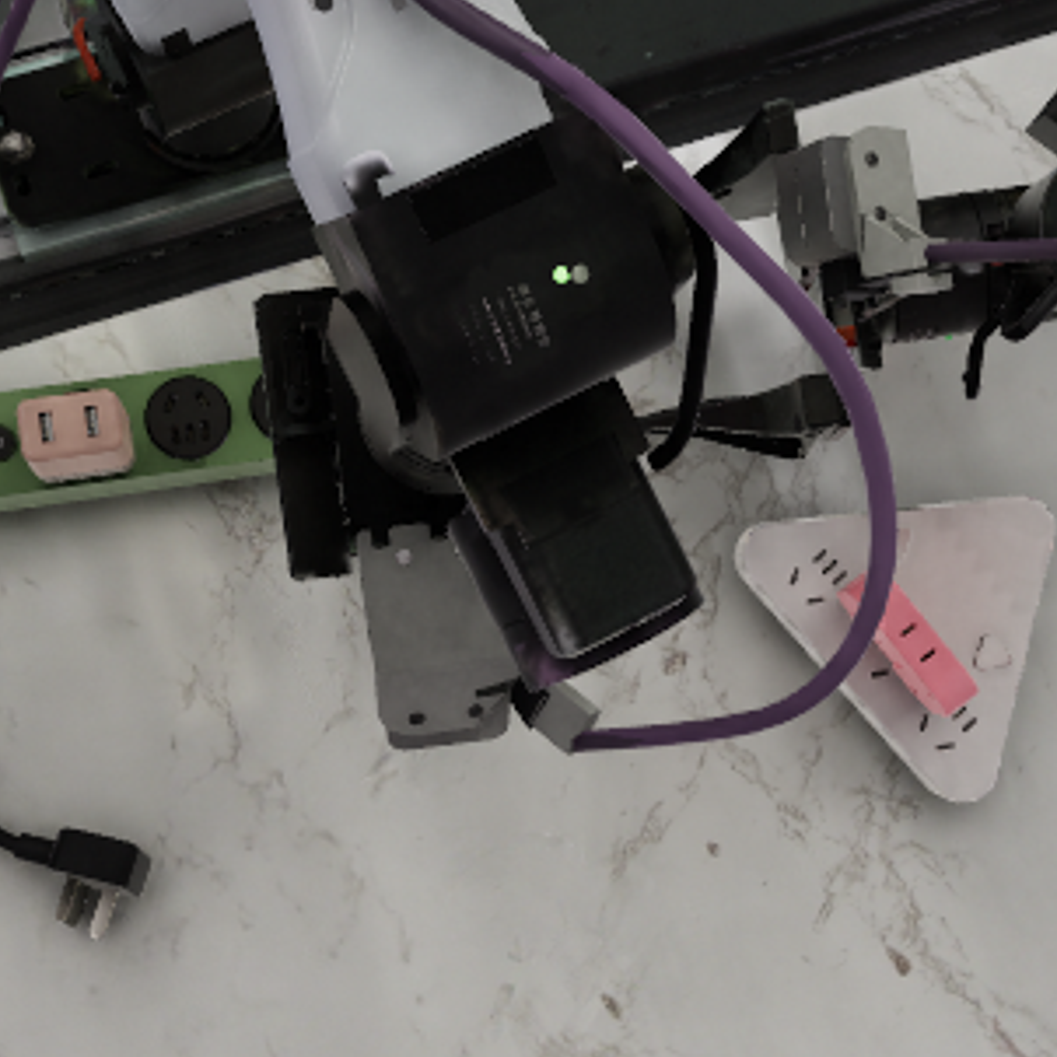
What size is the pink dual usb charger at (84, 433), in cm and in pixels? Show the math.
True size ~ 4.4 cm
Edge pixels: (21, 443), (132, 427)
Size in the image = sqrt((132 - 21)**2 + (443 - 427)**2) = 112 px
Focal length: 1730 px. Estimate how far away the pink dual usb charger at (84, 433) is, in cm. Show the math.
Depth = focal length * true size / size in the image = 1730 * 4.4 / 112 = 68.0 cm
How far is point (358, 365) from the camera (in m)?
0.434
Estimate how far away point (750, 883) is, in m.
0.763
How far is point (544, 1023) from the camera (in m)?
0.746
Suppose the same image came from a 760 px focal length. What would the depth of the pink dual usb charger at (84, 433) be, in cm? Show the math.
Depth = focal length * true size / size in the image = 760 * 4.4 / 112 = 29.9 cm
